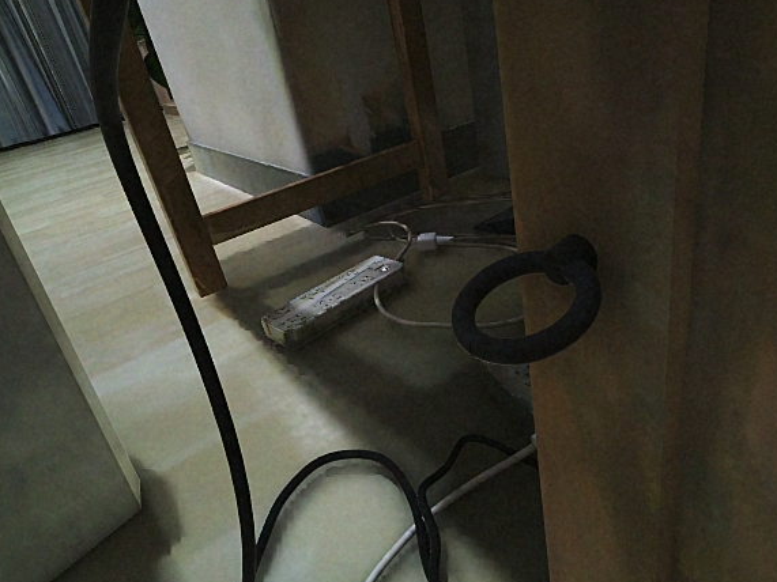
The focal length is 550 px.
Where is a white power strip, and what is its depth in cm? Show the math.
Position in the image: (293, 316)
Edge pixels: (269, 337), (404, 264)
Size in the image = √((404 − 269)² + (337 − 264)²) = 153 px
True size ≈ 21.1 cm
Distance from the camera = focal length × true size ÷ size in the image = 550 × 21.1 ÷ 153 = 75.8 cm
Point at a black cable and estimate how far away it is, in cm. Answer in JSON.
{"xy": [109, 8], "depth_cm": 4.9}
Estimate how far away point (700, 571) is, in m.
0.183
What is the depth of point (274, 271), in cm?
91.9
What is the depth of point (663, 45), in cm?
11.7
